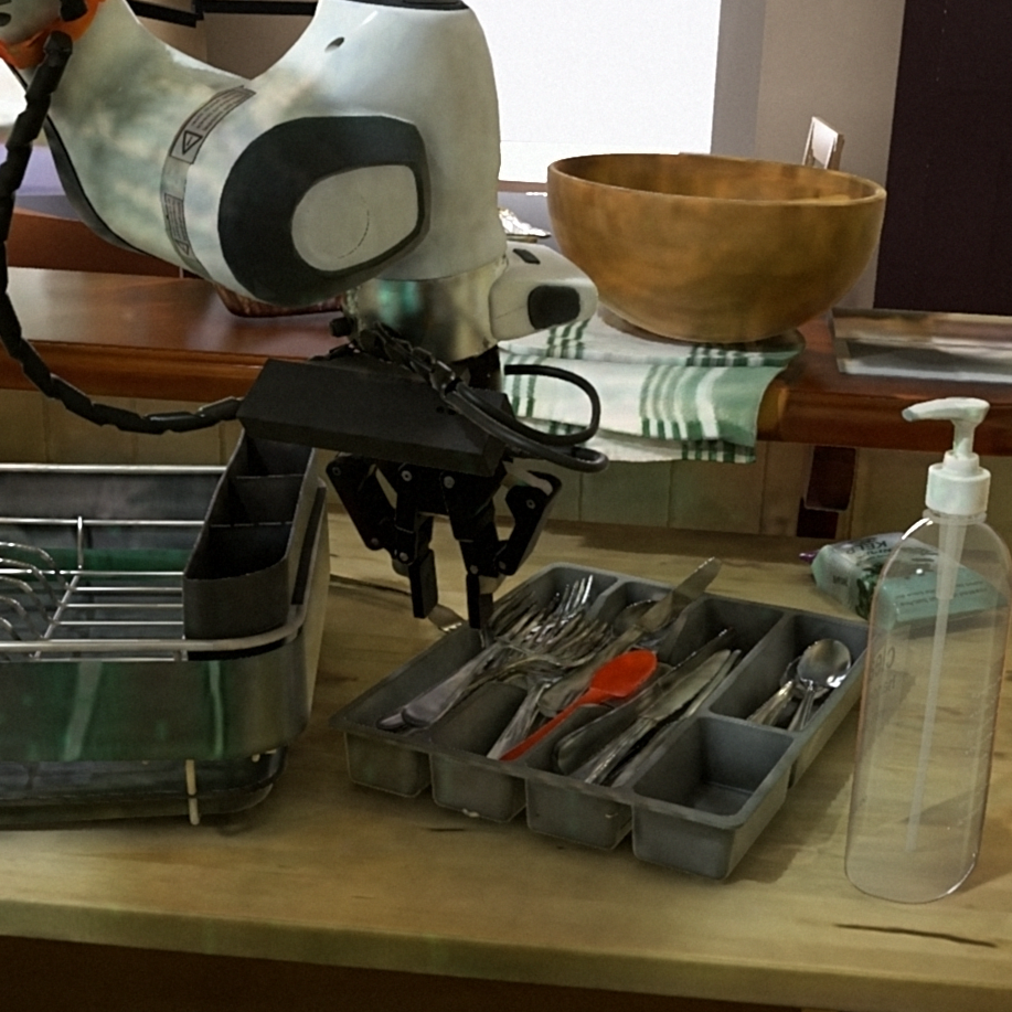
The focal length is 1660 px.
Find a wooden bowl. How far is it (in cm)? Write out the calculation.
Position in the image: (752, 249)
Opposite edges: (555, 238), (870, 259)
Size in pixels = √((870 − 555)² + (259 − 238)²) = 316 px
Real size ≈ 25.0 cm
Depth = focal length × real size / size in pixels = 1660 × 25.0 / 316 = 131.3 cm
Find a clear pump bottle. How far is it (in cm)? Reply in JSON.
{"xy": [922, 640], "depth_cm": 83.2}
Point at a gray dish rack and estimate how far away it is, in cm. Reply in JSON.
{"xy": [3, 698], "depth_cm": 86.6}
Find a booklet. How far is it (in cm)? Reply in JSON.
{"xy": [914, 351], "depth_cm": 139.4}
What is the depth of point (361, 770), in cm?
97.4
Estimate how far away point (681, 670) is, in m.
1.087
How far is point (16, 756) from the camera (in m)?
0.879
